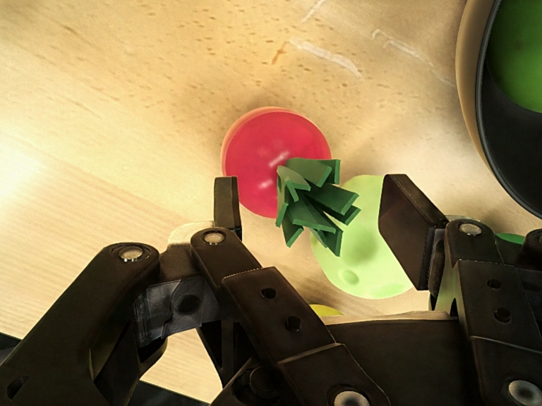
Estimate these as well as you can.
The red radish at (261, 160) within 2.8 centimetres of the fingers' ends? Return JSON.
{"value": false}
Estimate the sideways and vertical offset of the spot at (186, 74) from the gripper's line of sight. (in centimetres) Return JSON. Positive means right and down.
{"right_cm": -4.3, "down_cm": -2.4}
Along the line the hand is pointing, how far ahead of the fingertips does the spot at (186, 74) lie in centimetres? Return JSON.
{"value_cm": 9.9}
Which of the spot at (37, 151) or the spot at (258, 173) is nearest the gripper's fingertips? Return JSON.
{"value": "spot at (258, 173)"}
